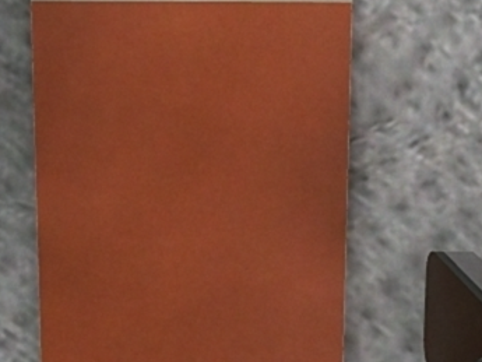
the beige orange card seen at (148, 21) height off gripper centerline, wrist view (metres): up: 0.050
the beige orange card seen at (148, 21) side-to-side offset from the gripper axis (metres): left: 0.009
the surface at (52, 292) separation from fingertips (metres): 0.040
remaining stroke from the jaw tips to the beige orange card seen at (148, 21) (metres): 0.023
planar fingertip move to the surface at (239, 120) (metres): right: 0.010, up: 0.029
